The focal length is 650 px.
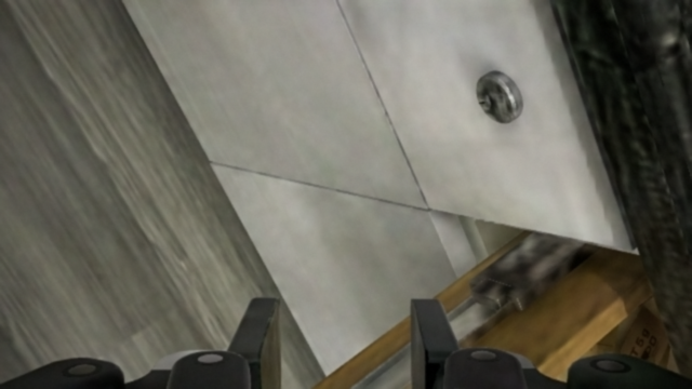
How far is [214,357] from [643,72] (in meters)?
0.176

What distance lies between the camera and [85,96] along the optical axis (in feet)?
3.086

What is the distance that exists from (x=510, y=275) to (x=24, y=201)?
782mm

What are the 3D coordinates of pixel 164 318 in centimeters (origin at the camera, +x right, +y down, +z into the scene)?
(-28.3, 19.4, 102.4)

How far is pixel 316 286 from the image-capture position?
782 mm

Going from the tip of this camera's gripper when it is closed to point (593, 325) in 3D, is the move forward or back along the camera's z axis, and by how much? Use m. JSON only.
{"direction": "forward", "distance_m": 0.159}

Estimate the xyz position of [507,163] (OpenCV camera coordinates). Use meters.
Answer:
(0.080, -0.015, 0.325)

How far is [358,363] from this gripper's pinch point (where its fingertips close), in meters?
0.221

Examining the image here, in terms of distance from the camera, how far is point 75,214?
0.951m

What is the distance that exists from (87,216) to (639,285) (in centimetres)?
82.4

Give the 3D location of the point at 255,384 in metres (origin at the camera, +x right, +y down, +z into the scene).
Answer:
(-0.016, 0.033, 0.113)

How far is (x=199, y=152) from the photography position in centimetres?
102.2

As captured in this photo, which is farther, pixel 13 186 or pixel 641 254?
pixel 13 186

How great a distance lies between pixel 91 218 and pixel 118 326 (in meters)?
0.171

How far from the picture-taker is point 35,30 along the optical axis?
0.903 metres

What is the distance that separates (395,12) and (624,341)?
0.876 ft

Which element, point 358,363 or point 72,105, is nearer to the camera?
point 358,363

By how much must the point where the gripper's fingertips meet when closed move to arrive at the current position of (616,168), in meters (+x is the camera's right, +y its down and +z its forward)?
(0.103, -0.044, 0.097)

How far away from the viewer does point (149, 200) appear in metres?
0.995

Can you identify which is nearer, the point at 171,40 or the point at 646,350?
the point at 646,350

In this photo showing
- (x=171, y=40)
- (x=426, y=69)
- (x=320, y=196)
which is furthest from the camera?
(x=171, y=40)

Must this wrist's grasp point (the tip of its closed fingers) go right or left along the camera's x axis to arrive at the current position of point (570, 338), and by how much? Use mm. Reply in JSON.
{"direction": "right", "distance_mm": 105}

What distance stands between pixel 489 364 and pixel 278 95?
46.4 centimetres

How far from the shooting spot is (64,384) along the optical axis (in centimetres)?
9.4

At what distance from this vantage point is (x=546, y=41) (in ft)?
0.852

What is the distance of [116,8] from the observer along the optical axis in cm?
94.6

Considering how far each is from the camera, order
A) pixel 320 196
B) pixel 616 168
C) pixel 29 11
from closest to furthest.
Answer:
pixel 616 168 < pixel 320 196 < pixel 29 11
